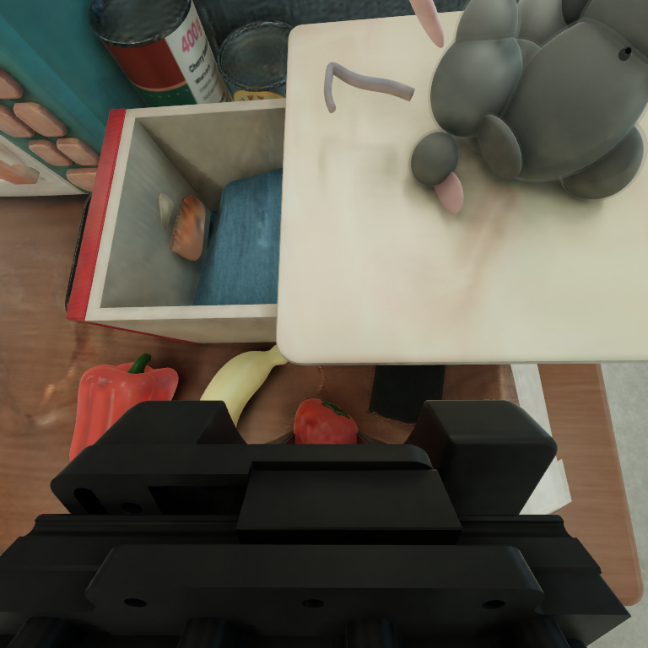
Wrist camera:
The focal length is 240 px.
range to the point at [210, 8]: 18 cm
estimated depth of the drawer @ [172, 203]: 15 cm
the point at [578, 408] to the point at [429, 241] depth separation: 8 cm
